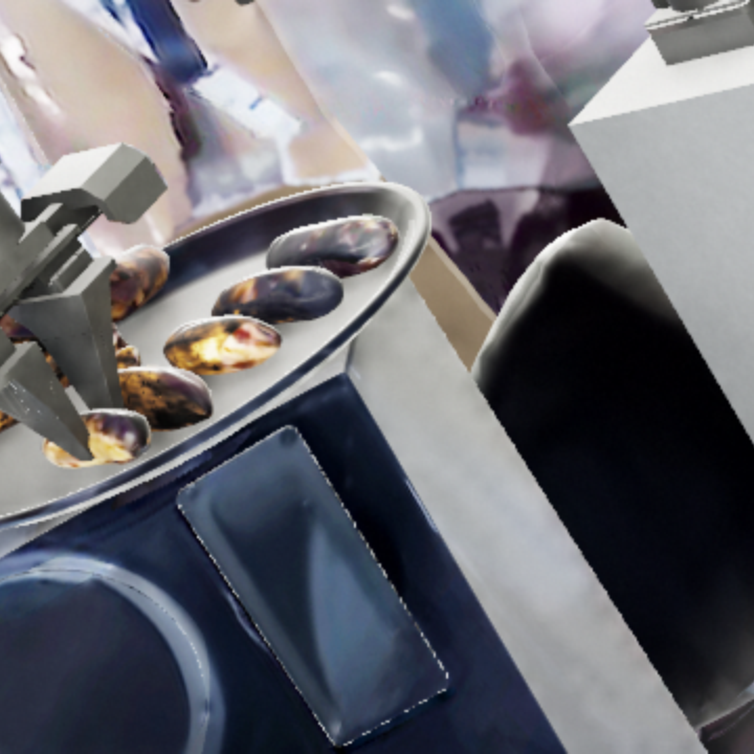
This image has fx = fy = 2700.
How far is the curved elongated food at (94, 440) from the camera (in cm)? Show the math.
Actual size ≈ 2.4 cm
Endpoints: (93, 410), (96, 464)
Size in the image = √((96 − 93)² + (464 − 410)²) = 54 px
Depth = focal length × actual size ÷ size in the image = 2700 × 2.4 ÷ 54 = 120.0 cm
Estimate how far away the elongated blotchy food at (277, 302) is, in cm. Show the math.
Actual size ≈ 2.6 cm
Endpoints: (274, 270), (280, 324)
Size in the image = √((280 − 274)² + (324 − 270)²) = 54 px
Depth = focal length × actual size ÷ size in the image = 2700 × 2.6 ÷ 54 = 130.0 cm
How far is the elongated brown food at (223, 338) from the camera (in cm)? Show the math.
Actual size ≈ 2.7 cm
Endpoints: (223, 316), (223, 374)
Size in the image = 374 − 316 = 58 px
Depth = focal length × actual size ÷ size in the image = 2700 × 2.7 ÷ 58 = 125.7 cm
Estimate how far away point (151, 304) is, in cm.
141.2
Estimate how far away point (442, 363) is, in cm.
138.1
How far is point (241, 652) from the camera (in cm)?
124.9
